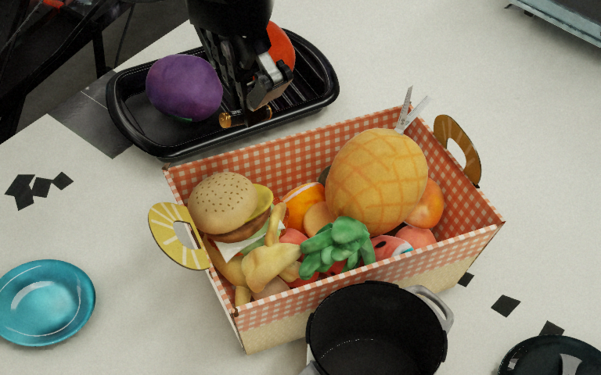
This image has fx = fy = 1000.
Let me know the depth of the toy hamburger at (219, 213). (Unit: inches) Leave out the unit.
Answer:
35.1
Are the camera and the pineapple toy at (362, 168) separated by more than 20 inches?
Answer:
Yes
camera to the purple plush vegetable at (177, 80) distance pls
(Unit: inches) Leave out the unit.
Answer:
41.7
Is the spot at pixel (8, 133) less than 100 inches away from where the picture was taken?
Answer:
Yes
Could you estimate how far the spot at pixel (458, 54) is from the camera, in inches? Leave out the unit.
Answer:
47.8
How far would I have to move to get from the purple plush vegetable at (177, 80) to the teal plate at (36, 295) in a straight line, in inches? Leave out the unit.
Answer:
10.8
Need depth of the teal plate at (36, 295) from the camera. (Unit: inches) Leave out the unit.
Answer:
36.7
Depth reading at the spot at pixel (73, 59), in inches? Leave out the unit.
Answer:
92.8
